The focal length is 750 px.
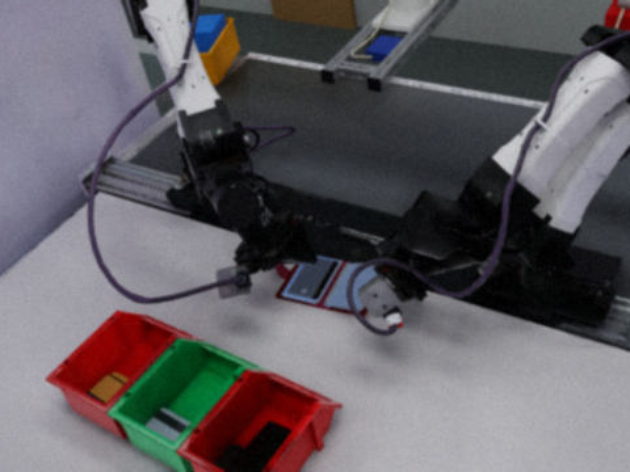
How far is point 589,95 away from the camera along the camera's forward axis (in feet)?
2.887

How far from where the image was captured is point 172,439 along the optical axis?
39.79 inches

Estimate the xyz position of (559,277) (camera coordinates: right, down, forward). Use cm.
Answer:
(34.6, 5.9, 105.4)

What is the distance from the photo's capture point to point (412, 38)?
5.606 ft

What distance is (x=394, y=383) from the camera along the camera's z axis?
1.043 m

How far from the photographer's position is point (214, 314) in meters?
1.197

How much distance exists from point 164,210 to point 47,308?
0.283 meters

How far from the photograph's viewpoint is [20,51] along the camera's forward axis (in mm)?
1340

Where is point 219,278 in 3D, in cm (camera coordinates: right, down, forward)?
(-13.3, 6.0, 106.1)

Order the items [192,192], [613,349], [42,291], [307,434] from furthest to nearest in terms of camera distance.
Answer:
1. [192,192]
2. [42,291]
3. [613,349]
4. [307,434]

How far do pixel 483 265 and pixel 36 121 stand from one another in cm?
85.2

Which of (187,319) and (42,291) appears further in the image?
(42,291)

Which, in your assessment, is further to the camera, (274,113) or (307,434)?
(274,113)

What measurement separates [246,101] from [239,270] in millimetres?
714

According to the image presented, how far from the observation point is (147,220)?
1402 mm

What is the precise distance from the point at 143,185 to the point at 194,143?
52.5 centimetres

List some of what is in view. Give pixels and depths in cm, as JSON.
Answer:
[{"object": "green bin", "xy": [184, 373], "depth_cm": 108.0}, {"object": "yellow tub", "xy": [210, 62], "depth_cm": 170.5}, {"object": "red bin", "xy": [92, 362], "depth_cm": 109.6}]

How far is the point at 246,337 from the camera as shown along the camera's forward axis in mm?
1149
